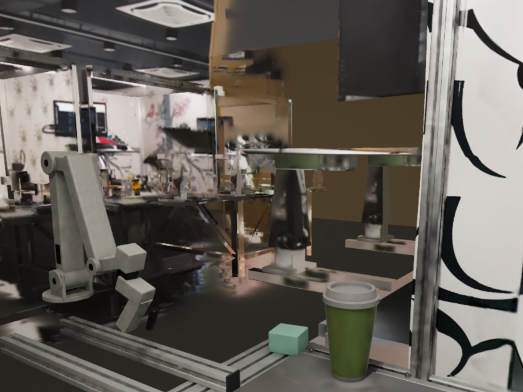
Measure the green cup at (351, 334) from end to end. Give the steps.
Physical span: about 16.2 cm
Endpoints: (351, 280), (351, 382)
Span in pixels = 382 - 280 = 102 px
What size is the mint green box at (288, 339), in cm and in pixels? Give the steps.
Physical span: about 7.9 cm
Endpoints: (268, 336), (308, 342)
Span in pixels = sqrt((308 - 268)^2 + (342 - 336)^2) = 40 px
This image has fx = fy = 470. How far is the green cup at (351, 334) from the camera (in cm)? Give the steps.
Depth = focal length * physical span / span in pixels = 470 * 16.2 / 102 = 74.6 cm
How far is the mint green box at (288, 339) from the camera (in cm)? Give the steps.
Depth = focal length * physical span / span in pixels = 470 * 7.9 / 40 = 92.8 cm
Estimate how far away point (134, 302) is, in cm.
71.1
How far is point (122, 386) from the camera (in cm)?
68.0
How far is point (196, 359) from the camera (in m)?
0.77
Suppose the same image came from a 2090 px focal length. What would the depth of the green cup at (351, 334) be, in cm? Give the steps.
Depth = focal length * physical span / span in pixels = 2090 * 16.2 / 102 = 331.9 cm
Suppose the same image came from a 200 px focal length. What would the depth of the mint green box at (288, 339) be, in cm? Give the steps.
Depth = focal length * physical span / span in pixels = 200 * 7.9 / 40 = 39.5 cm
